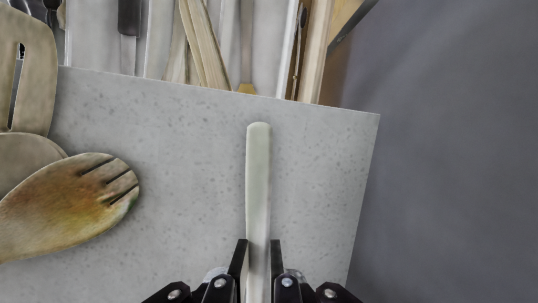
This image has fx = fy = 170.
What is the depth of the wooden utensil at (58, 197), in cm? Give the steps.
Real size ≈ 6.1 cm
Endpoints: (46, 165), (78, 245)
Apparent size = √((78 - 46)² + (245 - 165)²) = 86 px
Distance = focal length × real size / apparent size = 170 × 6.1 / 86 = 12.1 cm
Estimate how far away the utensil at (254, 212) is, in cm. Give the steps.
Real size ≈ 1.7 cm
Endpoints: (245, 212), (270, 212)
Apparent size = 270 - 245 = 25 px
Distance = focal length × real size / apparent size = 170 × 1.7 / 25 = 11.6 cm
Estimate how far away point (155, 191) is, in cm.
13.9
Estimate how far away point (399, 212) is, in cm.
11.1
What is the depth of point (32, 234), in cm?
12.1
